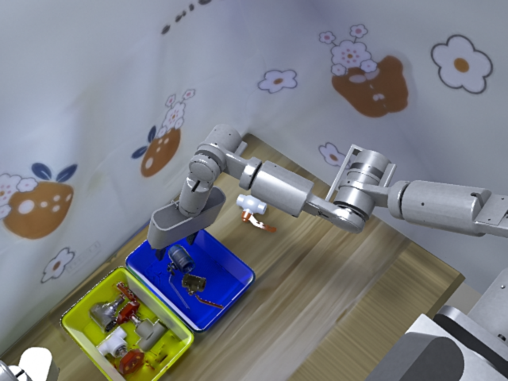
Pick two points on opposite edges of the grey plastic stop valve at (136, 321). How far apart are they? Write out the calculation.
Physical span ≈ 10.6 cm
Opposite edges: (122, 308), (158, 341)
Span in pixels = sqrt((158 - 122)^2 + (341 - 308)^2) = 49 px
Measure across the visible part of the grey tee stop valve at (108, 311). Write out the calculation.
Physical span ≈ 9.9 cm
Opposite edges: (96, 323), (129, 291)
Span in pixels = sqrt((129 - 96)^2 + (323 - 291)^2) = 46 px
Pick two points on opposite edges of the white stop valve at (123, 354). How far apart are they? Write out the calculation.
Physical span ≈ 9.4 cm
Opposite edges: (107, 336), (136, 368)
Span in pixels = sqrt((136 - 107)^2 + (368 - 336)^2) = 43 px
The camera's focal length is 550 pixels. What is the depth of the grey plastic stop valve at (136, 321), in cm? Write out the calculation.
Distance from the camera = focal length * physical span / span in pixels = 550 * 10.6 / 49 = 119.0 cm
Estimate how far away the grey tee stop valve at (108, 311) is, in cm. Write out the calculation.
Distance from the camera = focal length * physical span / span in pixels = 550 * 9.9 / 46 = 118.4 cm
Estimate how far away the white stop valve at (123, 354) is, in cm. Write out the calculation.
Distance from the camera = focal length * physical span / span in pixels = 550 * 9.4 / 43 = 120.2 cm
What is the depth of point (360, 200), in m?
0.947
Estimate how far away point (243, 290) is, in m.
1.181
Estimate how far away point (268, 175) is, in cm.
95.8
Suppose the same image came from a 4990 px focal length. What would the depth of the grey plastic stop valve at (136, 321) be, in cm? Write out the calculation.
Distance from the camera = focal length * physical span / span in pixels = 4990 * 10.6 / 49 = 1079.5 cm
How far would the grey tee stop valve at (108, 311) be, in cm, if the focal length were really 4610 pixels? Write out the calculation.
Distance from the camera = focal length * physical span / span in pixels = 4610 * 9.9 / 46 = 992.2 cm
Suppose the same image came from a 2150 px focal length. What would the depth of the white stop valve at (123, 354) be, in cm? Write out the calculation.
Distance from the camera = focal length * physical span / span in pixels = 2150 * 9.4 / 43 = 470.0 cm
